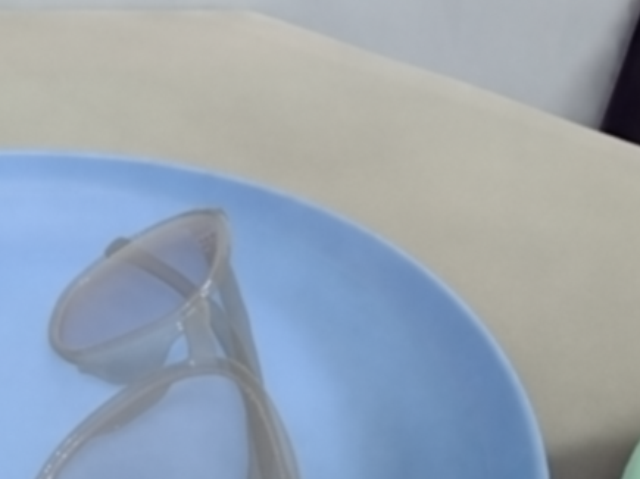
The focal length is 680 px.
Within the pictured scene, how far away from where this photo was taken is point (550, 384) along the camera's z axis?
176mm

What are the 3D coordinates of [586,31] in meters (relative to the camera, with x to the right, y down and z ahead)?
(0.369, -0.292, 1.022)

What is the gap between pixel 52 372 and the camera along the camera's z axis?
0.463ft

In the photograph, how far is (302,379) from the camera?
153 mm

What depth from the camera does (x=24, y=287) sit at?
0.556 ft

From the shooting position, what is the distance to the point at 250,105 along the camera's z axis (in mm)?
369

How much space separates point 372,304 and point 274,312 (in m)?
0.026

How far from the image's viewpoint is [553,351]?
19.0 centimetres

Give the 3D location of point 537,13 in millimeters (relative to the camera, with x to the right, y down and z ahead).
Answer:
(279, -294, 940)

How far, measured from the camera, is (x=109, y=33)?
0.494 metres

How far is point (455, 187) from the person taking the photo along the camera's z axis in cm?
29.6

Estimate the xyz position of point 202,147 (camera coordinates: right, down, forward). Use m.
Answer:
(-0.053, -0.040, 0.297)

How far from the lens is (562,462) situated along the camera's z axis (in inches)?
5.92
